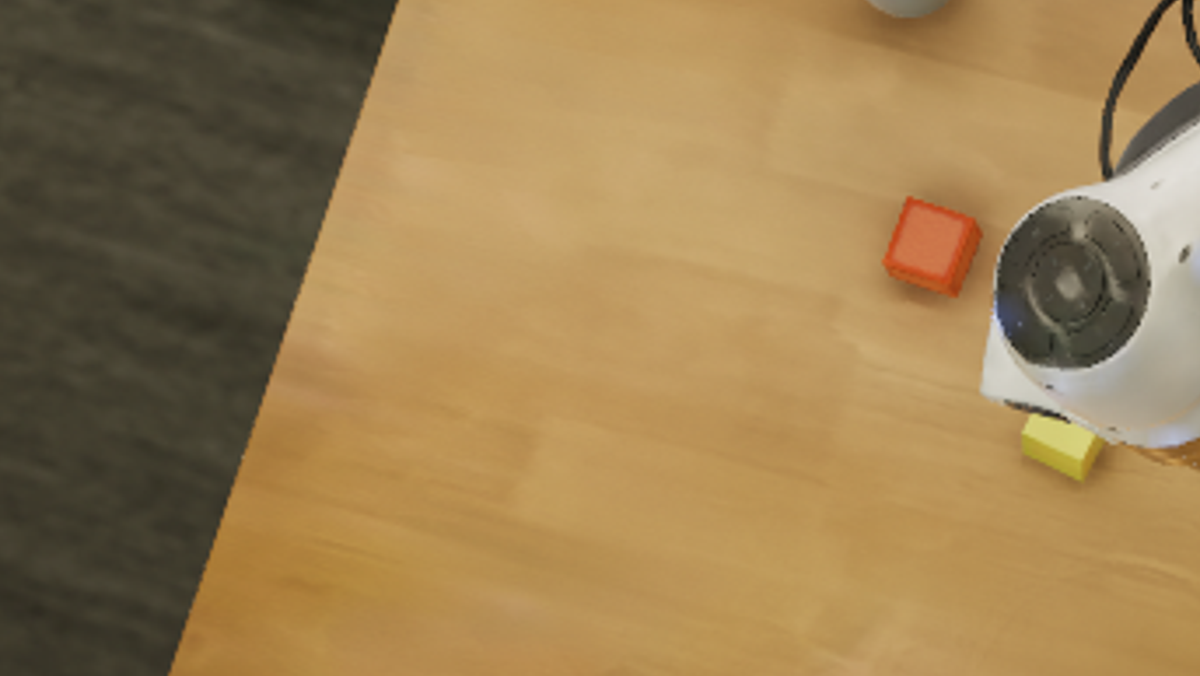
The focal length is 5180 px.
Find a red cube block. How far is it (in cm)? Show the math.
Pixel: (918, 257)
Opposite edges: (917, 287), (948, 206)
Apparent size = sqrt((948 - 917)^2 + (287 - 206)^2) = 87 px
Actual size: about 4.3 cm
Depth = focal length * actual size / apparent size = 5180 * 4.3 / 87 = 256.0 cm
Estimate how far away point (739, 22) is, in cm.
267.0
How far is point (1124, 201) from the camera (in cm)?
207.3
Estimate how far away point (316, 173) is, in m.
3.474
